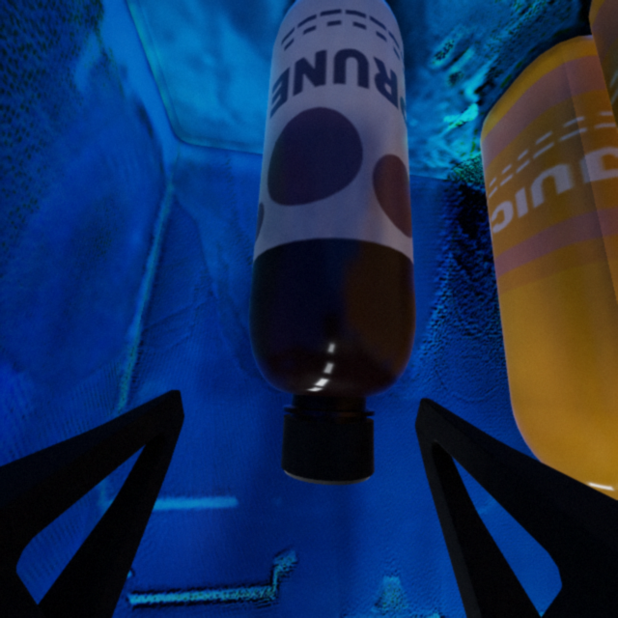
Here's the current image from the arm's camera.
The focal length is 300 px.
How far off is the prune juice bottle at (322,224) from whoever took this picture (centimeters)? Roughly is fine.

9 cm.

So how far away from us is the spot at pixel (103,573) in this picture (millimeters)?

75 mm.

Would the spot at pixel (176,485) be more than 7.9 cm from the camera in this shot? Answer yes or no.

Yes.

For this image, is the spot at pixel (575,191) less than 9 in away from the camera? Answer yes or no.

Yes.

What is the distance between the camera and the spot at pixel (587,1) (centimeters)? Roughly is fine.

13 cm.

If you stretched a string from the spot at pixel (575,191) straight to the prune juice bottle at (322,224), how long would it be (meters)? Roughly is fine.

0.11 m.

